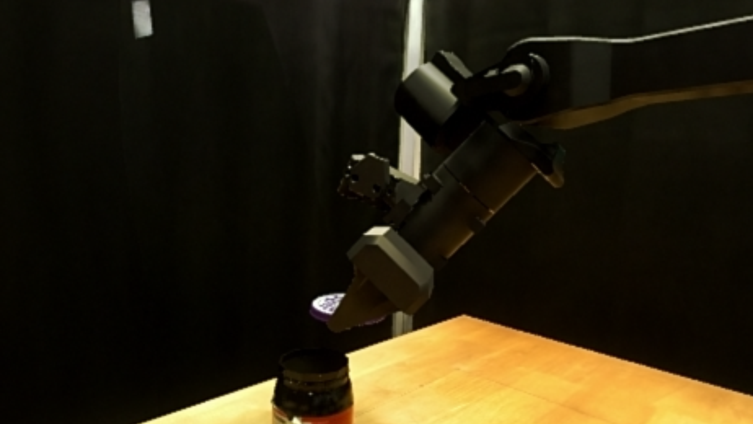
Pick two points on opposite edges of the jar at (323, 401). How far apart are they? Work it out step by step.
True size: about 7.0 cm
Edge pixels: (270, 401), (353, 401)
Size in the image = 353 - 270 = 83 px
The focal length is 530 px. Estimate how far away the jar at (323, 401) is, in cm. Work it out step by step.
Depth = focal length * true size / size in the image = 530 * 7.0 / 83 = 44.7 cm
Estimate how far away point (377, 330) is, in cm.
123.3
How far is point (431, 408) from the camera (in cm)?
66.0
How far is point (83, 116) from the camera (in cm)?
71.3
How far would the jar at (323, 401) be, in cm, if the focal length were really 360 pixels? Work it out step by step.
Depth = focal length * true size / size in the image = 360 * 7.0 / 83 = 30.4 cm
